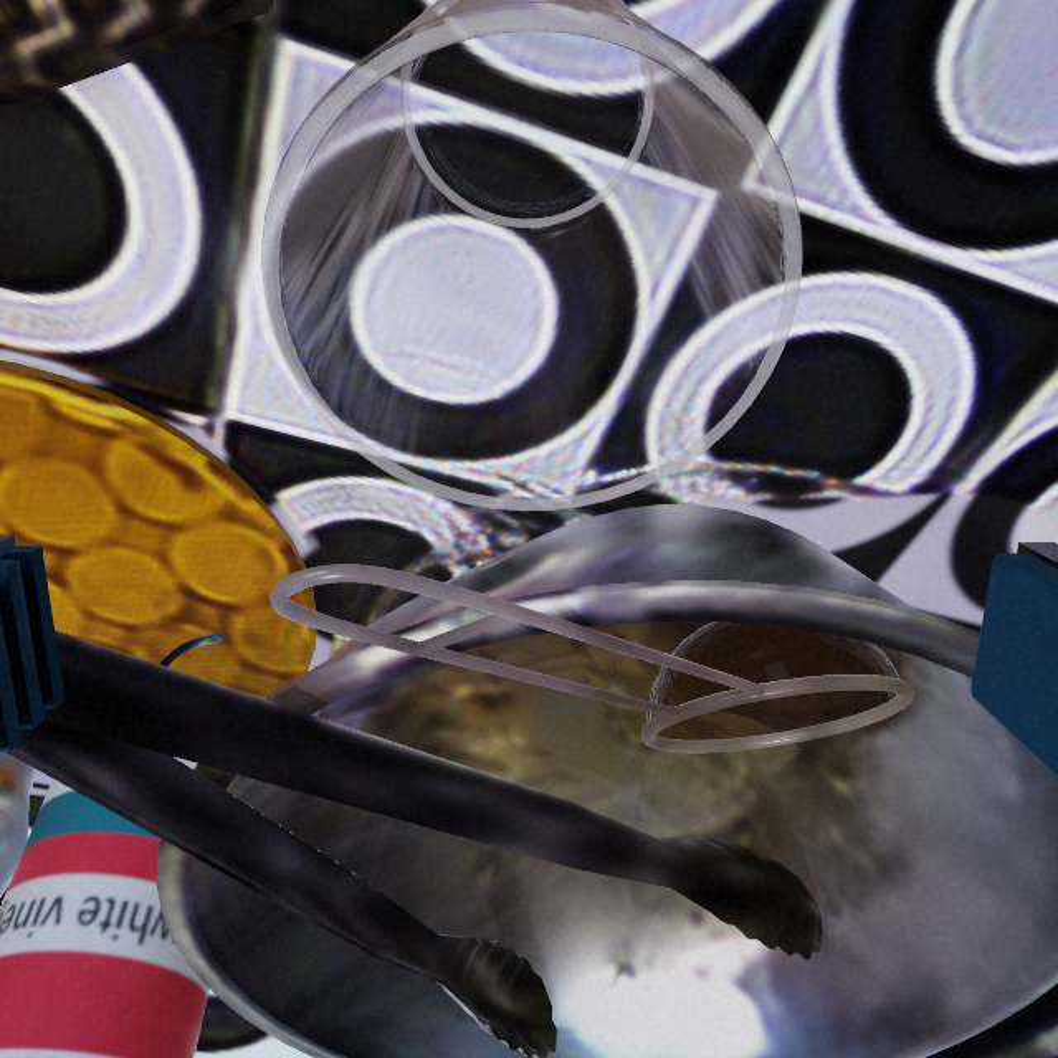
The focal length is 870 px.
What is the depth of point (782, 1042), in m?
0.292
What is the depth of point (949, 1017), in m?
0.262
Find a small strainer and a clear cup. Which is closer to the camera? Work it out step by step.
Small strainer: at (757, 665), depth ≈ 22.8 cm
Clear cup: at (612, 295), depth ≈ 16.6 cm
Comparison: 16.6 < 22.8
Answer: clear cup
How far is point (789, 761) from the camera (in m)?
0.302
